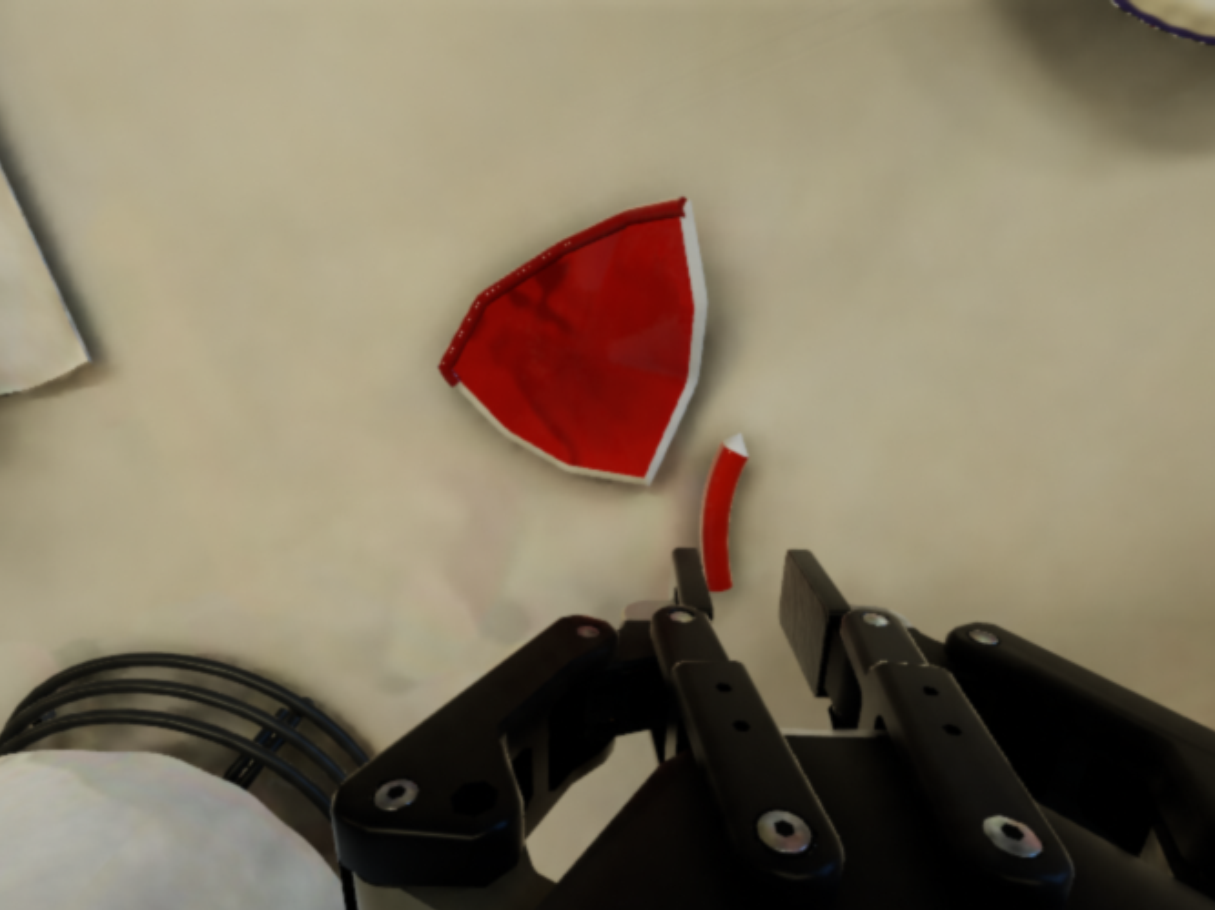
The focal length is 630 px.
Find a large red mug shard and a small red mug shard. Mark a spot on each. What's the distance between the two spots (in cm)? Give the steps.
Large red mug shard: pixel (602, 390), depth ≈ 20.4 cm
Small red mug shard: pixel (709, 526), depth ≈ 21.0 cm
Offset across the image ≈ 5.7 cm
Depth offset = 21.0 - 20.4 = 0.6 cm
Straight-line distance = sqrt(offset across the image^2 + depth offset^2) = sqrt(5.7^2 + 0.6^2) = 5.7 cm
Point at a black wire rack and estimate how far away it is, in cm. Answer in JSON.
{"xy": [33, 712], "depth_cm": 23.4}
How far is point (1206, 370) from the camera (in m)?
0.205
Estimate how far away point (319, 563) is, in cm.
23.2
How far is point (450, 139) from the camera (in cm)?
18.5
